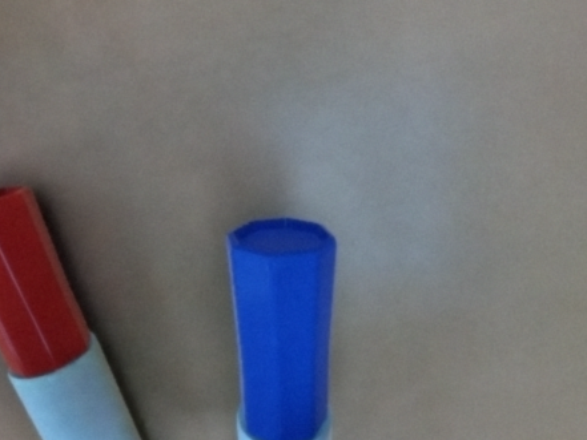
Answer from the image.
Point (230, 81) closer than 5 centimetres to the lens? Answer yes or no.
No.
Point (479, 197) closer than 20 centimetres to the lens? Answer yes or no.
Yes.
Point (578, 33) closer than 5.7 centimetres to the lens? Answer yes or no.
No.
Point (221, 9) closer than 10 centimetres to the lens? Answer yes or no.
Yes.
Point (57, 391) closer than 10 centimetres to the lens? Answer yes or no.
Yes.
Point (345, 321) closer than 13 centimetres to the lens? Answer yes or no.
Yes.
